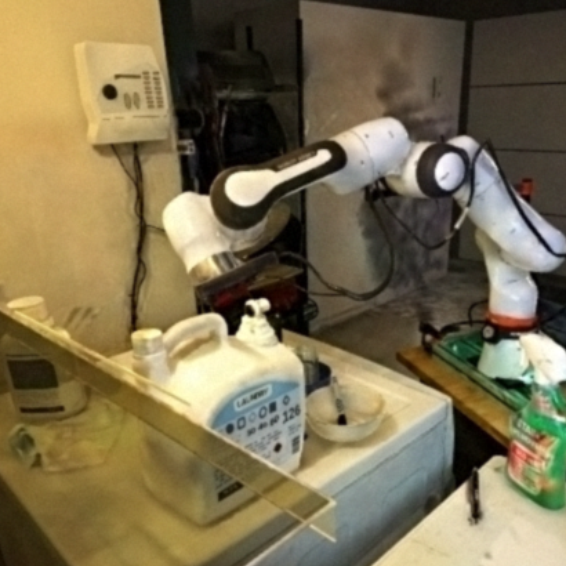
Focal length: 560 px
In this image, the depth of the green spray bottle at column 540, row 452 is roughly 81 cm.
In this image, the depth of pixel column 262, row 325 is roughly 82 cm.
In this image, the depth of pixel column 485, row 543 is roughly 76 cm.
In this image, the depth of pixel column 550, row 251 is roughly 116 cm.
